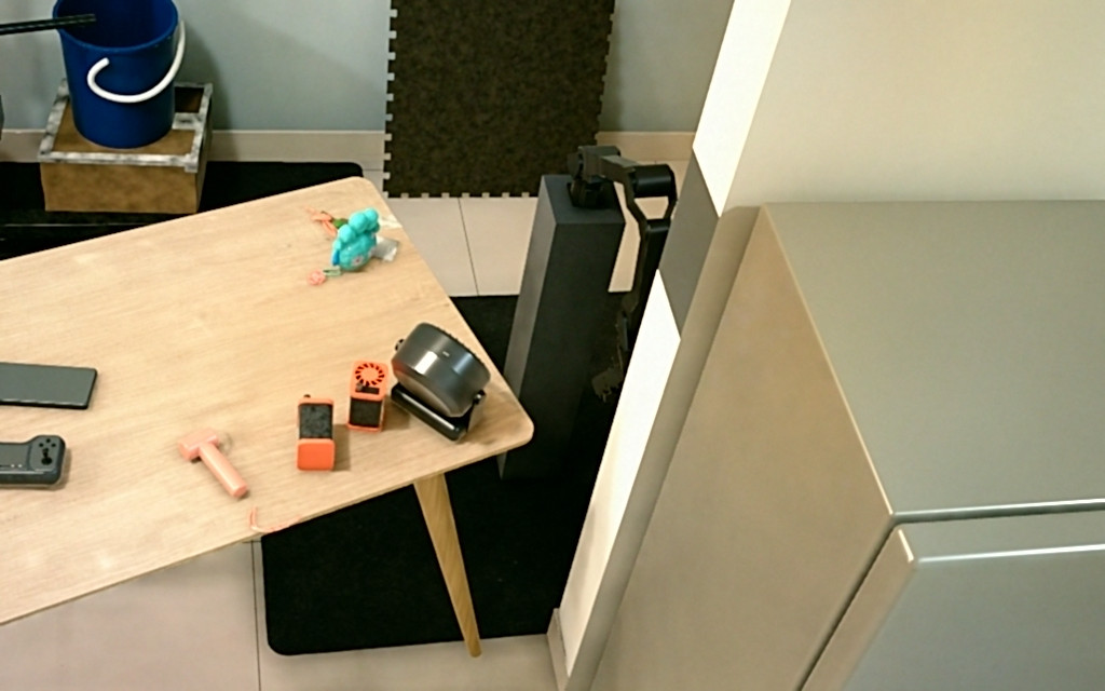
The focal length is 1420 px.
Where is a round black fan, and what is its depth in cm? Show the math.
Location: (421, 370)
Edges: (395, 349), (483, 409)
Size in pixels = √((483 − 395)² + (409 − 349)²) = 107 px
True size ≈ 17.8 cm
Distance from the camera = focal length × true size ÷ size in pixels = 1420 × 17.8 ÷ 107 = 236.2 cm
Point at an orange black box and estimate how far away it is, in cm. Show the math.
Location: (312, 449)
Edges: (315, 398), (315, 470)
Size in pixels = 470 − 398 = 72 px
True size ≈ 11.5 cm
Distance from the camera = focal length × true size ÷ size in pixels = 1420 × 11.5 ÷ 72 = 226.8 cm
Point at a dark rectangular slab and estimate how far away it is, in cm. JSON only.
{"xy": [43, 381], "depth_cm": 228.4}
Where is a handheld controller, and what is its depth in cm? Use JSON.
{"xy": [49, 449], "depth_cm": 216.6}
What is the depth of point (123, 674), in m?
2.801
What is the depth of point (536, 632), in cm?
300.8
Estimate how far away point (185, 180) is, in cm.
342.1
